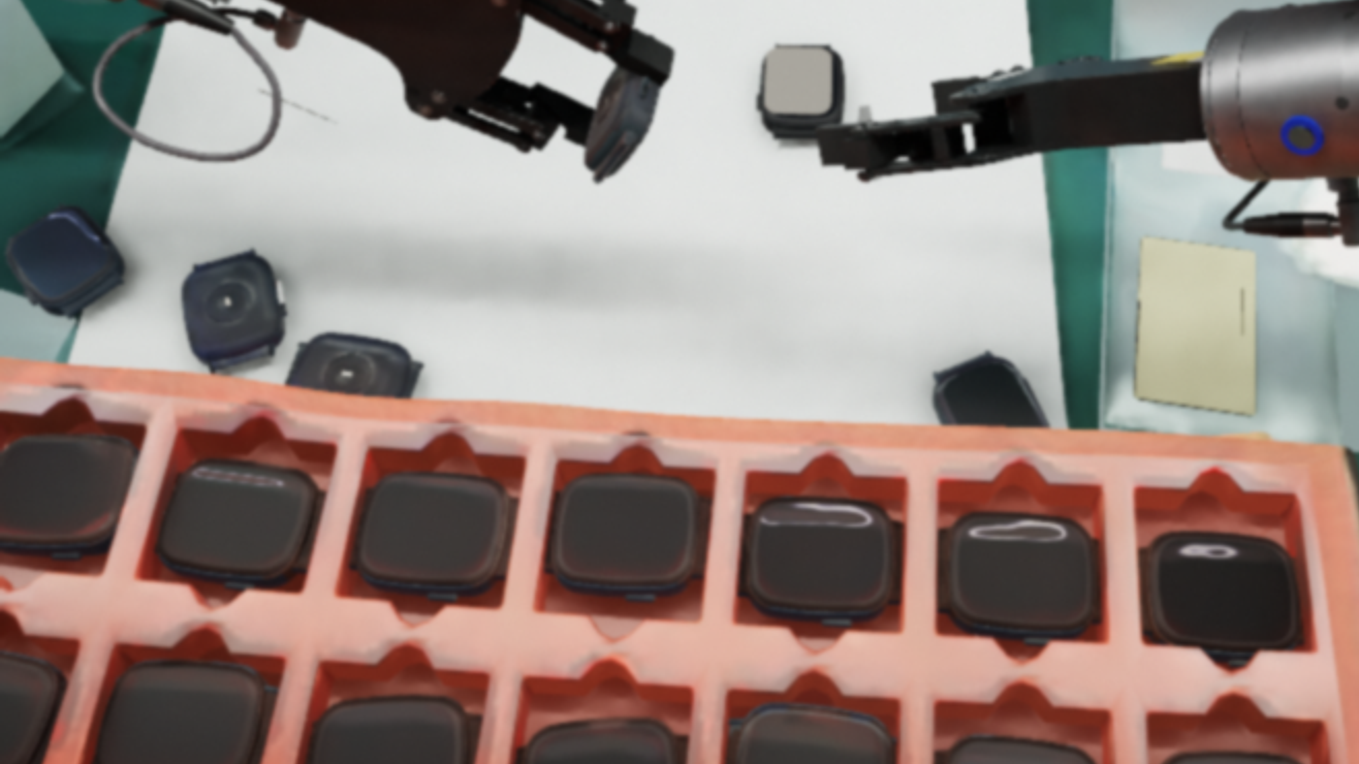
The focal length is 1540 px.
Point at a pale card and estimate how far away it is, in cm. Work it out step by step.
Location: (1188, 347)
Edge pixels: (1136, 323), (1255, 328)
Apparent size = sqrt((1255 - 1136)**2 + (328 - 323)**2) = 119 px
Actual size ~ 5.4 cm
Distance = focal length * actual size / apparent size = 1540 * 5.4 / 119 = 69.9 cm
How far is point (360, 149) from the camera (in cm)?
75.6
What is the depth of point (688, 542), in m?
0.522
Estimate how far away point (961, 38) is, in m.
0.795
